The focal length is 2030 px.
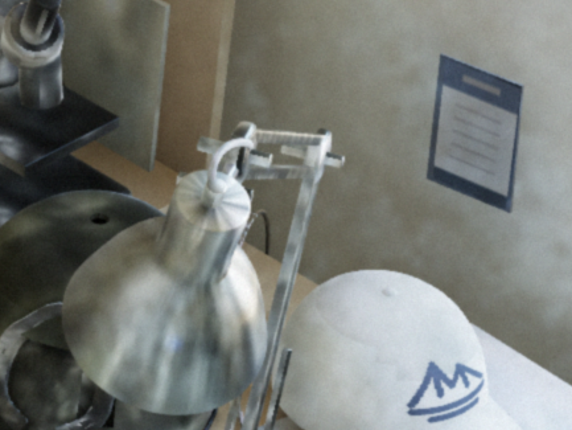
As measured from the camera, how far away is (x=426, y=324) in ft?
6.067

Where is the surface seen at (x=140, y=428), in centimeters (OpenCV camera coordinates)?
(-12.9, 18.9, 179.7)

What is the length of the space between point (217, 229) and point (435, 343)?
598 millimetres

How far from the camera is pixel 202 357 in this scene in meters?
1.342

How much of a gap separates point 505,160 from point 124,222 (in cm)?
45.2

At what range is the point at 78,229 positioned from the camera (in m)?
1.826

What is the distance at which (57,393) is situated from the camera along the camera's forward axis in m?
1.782

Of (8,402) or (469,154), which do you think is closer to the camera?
(8,402)

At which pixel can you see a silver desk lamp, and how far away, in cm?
(177,351), 133.5 cm

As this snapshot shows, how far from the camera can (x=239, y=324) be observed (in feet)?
4.433

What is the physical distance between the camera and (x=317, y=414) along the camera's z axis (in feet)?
6.079

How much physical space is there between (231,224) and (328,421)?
0.595 m

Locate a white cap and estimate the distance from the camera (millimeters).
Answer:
(394, 404), 1825 millimeters

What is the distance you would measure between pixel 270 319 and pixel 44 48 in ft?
1.490

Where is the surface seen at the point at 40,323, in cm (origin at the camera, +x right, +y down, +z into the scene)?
(-21.6, 9.5, 177.7)

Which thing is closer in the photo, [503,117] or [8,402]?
[8,402]

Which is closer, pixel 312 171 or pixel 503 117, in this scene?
pixel 312 171

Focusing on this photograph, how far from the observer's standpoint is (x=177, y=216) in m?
1.286

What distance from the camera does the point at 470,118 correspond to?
2103mm
